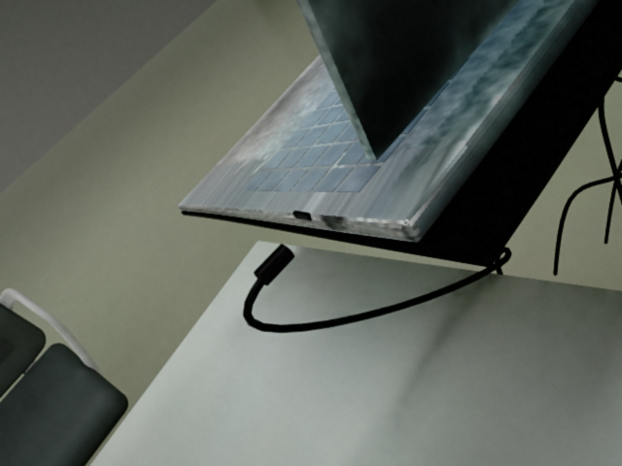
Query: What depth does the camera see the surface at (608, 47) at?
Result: About 201 mm
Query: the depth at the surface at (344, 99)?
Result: About 167 mm
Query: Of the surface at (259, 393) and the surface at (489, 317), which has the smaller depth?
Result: The surface at (489, 317)
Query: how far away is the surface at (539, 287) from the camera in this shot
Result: About 297 mm
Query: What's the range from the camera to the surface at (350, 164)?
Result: About 240 mm
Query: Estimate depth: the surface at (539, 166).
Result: About 180 mm
